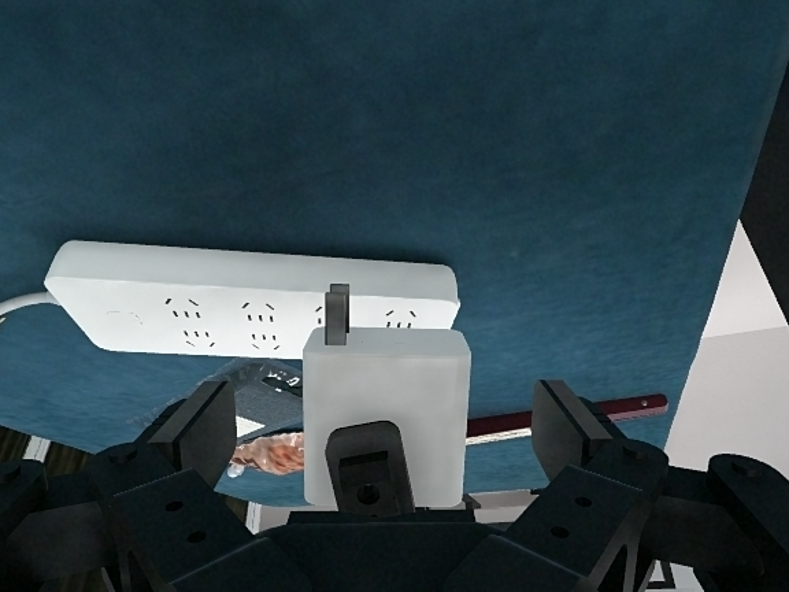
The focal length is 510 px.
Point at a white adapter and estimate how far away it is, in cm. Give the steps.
Pixel: (396, 387)
Opposite edges: (302, 394), (468, 396)
Size in pixels = sqrt((468 - 302)**2 + (396 - 394)**2) = 166 px
Actual size ~ 4.9 cm
Distance from the camera = focal length * actual size / size in pixels = 510 * 4.9 / 166 = 15.1 cm
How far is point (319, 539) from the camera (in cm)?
7.8
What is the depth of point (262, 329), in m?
0.326
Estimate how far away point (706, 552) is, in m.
0.096
